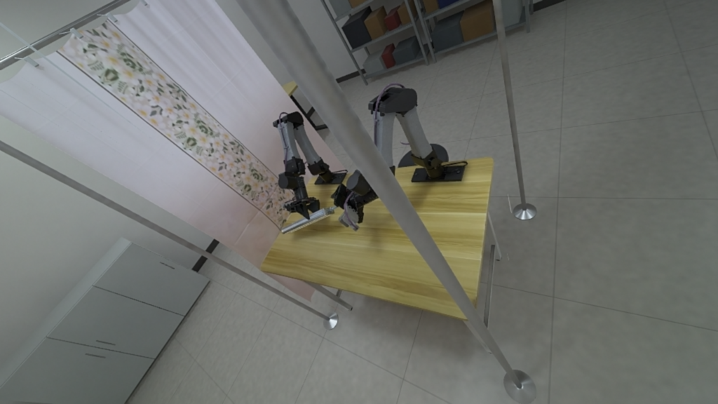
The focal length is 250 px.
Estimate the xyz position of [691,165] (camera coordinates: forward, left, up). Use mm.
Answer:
(1261, -1645, 179)

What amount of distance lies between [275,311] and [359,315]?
79.9 centimetres

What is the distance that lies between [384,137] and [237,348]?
6.911 feet

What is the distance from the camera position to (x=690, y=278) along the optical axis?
3.396ft

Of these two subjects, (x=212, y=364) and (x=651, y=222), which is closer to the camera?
(x=651, y=222)

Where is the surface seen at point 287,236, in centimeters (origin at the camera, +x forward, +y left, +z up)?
(131.9, 37.3, -18.0)

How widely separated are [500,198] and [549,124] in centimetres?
71.1

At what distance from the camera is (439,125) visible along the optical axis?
244.9 centimetres

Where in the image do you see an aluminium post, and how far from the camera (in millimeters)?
(317, 216), 1077 millimeters

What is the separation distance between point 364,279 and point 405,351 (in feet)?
2.48

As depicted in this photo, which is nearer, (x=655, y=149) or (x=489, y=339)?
(x=489, y=339)

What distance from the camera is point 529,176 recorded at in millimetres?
1659

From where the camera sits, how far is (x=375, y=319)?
5.233ft

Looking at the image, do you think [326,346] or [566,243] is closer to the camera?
[566,243]

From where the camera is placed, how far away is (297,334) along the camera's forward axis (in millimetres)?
1815

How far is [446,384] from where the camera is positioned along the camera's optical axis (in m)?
1.22

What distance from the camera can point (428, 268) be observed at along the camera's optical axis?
0.82 meters

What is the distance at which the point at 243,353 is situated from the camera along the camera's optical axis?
196.0 centimetres
